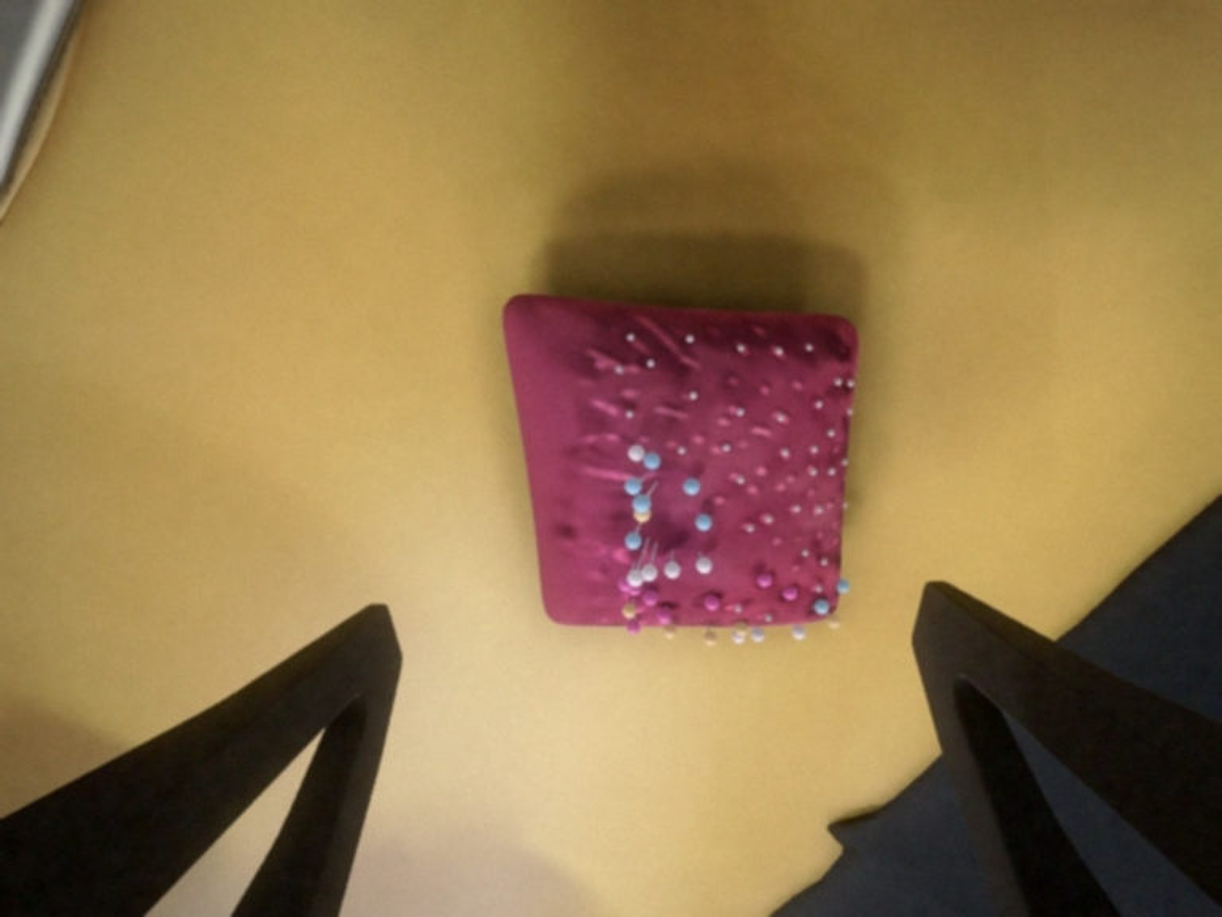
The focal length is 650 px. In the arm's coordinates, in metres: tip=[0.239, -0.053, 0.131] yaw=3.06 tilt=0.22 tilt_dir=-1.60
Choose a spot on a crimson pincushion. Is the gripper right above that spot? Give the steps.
Crimson pincushion: pixel (715, 430)
Where the gripper would land: (650, 513)
Error right in the picture: about 0.014 m
Error up in the picture: about 0.020 m
Picture right, in the arm's axes = (cos(yaw), sin(yaw)) = (cos(3.06), sin(3.06)) = (-0.997, 0.082)
Picture up, in the arm's axes = (-sin(yaw), cos(yaw)) = (-0.082, -0.997)
Move = error right * picture right + error up * picture up = 0.014 * (-0.997, 0.082) + 0.020 * (-0.082, -0.997) = (-0.016, -0.019) m
New position = tip + move = (0.239, -0.053) + (-0.016, -0.019) = (0.223, -0.072) m
Distance to move = sqrt((-0.016)^2 + (-0.019)^2) = 0.025 m
Lined up (within 0.02 m)? 0.025 >= 0.02, so no
